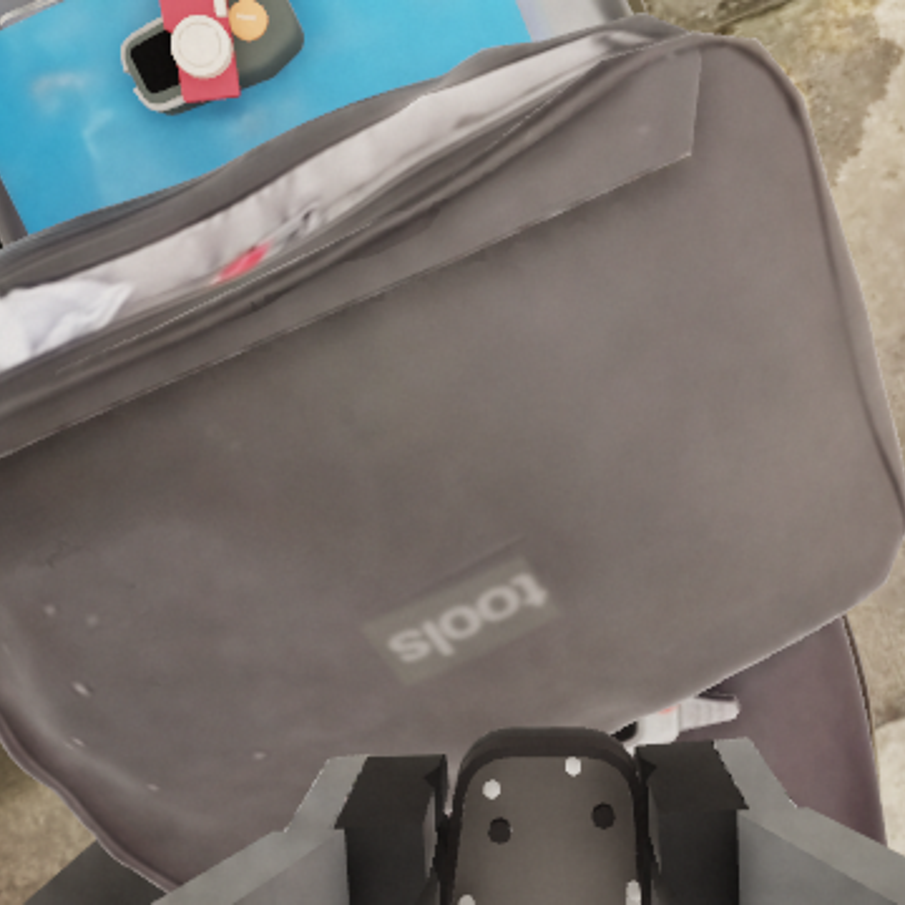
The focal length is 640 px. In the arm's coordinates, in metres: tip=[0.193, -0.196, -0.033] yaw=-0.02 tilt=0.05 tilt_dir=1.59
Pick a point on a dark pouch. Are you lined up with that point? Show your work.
Dark pouch: pixel (559, 343)
Going straight down, the gripper lands at: (540, 657)
Gap right in the picture ≈ 0.008 m
Gap up in the picture ≈ 0.067 m
Picture right, in the arm's axes = (cos(yaw), sin(yaw)) = (cos(-0.02), sin(-0.02)) = (1.000, -0.020)
Picture up, in the arm's axes = (-sin(yaw), cos(yaw)) = (0.020, 1.000)
Move = gap right × picture right + gap up × picture up = 0.008 × (1.000, -0.020) + 0.067 × (0.020, 1.000) = (0.009, 0.067) m
Target = tip + move = (0.193, -0.196) + (0.009, 0.067) = (0.202, -0.129) m
Length of the move = √(0.009² + 0.067²) = 0.068 m
Lined up (within 0.02 m)? 0.068 ≥ 0.02, so no
